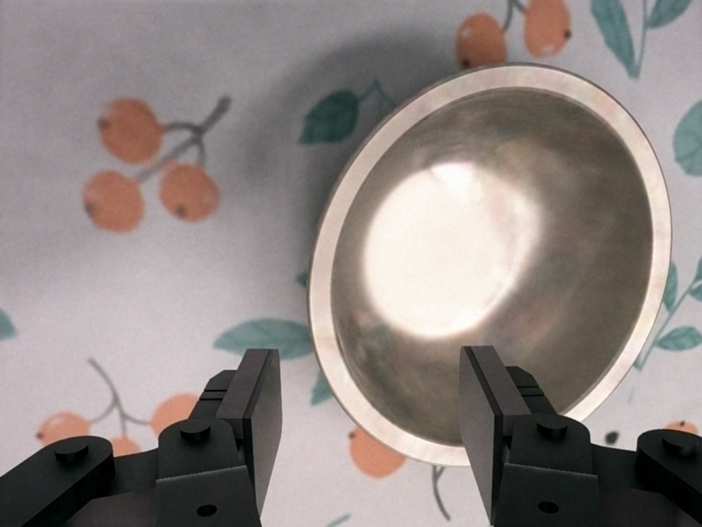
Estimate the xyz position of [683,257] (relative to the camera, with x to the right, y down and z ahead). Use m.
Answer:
(0.149, -0.003, 0.307)

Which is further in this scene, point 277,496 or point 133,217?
point 277,496

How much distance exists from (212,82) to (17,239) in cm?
7.9

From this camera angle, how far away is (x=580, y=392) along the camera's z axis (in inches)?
9.88

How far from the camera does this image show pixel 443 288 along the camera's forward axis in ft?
0.88

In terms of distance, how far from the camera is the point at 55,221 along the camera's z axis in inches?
8.50

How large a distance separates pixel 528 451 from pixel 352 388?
11.3cm

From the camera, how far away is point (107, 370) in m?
0.23

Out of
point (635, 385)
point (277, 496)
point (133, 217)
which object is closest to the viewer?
point (133, 217)

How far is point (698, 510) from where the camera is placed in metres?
0.10

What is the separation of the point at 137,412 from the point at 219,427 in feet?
0.45

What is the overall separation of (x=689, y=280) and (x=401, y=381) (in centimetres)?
15.1

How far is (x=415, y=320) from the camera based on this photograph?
0.27m

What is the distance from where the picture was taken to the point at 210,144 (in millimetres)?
227

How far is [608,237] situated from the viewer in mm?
259

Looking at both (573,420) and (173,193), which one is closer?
(573,420)

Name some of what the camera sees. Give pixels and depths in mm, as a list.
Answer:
- silver metal bowl [482,201]: 265 mm

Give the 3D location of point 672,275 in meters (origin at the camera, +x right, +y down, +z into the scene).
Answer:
(0.144, 0.005, 0.308)
